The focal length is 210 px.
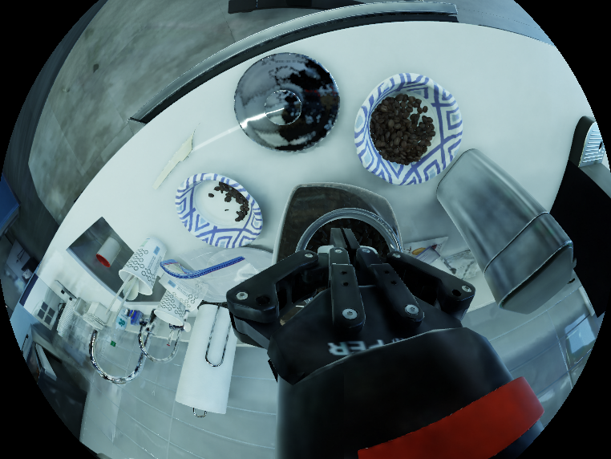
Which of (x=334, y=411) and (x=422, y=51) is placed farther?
(x=422, y=51)

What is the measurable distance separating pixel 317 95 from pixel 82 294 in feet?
5.918

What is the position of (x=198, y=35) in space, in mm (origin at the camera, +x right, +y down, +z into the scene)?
(-544, -983, 666)

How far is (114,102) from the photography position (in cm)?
82.2

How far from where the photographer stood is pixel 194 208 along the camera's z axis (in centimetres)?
33.8

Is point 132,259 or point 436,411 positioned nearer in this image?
point 436,411

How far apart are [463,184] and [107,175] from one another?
0.640 meters

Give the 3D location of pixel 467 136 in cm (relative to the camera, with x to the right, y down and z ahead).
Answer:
(25.1, -14.3, 24.1)

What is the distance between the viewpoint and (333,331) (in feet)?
0.233

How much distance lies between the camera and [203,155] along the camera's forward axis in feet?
0.934

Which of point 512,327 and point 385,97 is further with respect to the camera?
point 512,327

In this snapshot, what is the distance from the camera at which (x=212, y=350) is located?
0.435 metres

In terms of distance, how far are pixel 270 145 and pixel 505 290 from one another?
1.080ft

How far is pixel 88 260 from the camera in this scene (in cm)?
62.1

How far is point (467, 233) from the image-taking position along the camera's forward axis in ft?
0.759

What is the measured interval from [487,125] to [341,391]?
15.36 inches

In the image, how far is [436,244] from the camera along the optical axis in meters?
0.392
